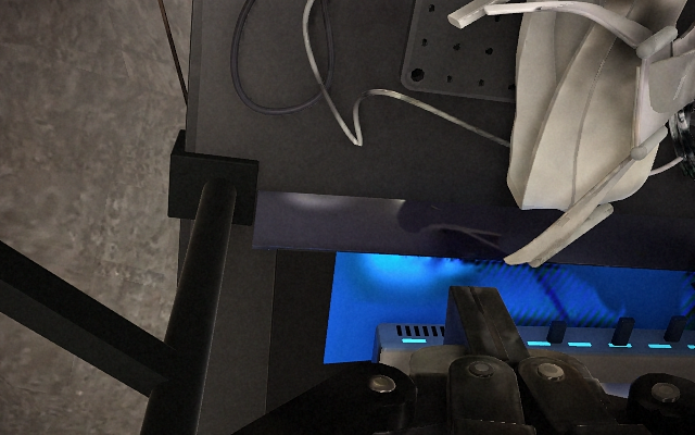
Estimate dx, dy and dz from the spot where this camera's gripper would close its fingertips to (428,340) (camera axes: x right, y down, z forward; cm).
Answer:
(3.3, 6.9, 36.3)

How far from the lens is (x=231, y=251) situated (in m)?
0.619

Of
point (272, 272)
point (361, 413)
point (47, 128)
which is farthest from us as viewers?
point (47, 128)

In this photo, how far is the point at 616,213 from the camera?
0.619 m

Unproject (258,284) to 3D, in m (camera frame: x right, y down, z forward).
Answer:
(-0.082, 0.062, 0.638)

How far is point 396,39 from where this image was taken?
53.2cm

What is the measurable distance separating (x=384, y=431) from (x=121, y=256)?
147.0 cm

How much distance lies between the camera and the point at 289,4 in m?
0.514

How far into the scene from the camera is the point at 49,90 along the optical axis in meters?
1.305

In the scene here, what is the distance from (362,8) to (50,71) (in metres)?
0.960

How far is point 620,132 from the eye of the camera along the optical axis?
0.461 metres

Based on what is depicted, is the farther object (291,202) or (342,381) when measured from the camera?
(291,202)

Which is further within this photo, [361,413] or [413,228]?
[413,228]

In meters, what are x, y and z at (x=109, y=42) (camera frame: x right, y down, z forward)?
(-0.436, -0.319, 1.268)

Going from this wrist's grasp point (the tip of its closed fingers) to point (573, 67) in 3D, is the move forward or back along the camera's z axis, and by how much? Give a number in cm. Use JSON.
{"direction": "forward", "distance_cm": 27.9}

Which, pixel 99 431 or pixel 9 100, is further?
pixel 99 431

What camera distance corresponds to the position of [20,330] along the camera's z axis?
1578mm

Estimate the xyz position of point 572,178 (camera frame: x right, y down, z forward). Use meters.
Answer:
(0.156, -0.027, 0.480)

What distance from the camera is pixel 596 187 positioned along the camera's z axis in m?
0.444

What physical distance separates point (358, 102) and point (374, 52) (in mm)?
41

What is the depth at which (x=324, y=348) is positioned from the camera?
564mm

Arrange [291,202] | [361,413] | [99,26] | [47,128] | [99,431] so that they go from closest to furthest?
[361,413] < [291,202] < [99,26] < [47,128] < [99,431]

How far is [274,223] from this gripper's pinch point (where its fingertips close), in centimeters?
38.2

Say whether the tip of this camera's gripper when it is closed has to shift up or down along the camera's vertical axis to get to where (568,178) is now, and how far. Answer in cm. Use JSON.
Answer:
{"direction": "up", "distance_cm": 5.3}

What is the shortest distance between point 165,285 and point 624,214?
3.750 feet

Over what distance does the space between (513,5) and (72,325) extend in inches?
12.39

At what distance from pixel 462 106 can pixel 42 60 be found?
3.242 ft
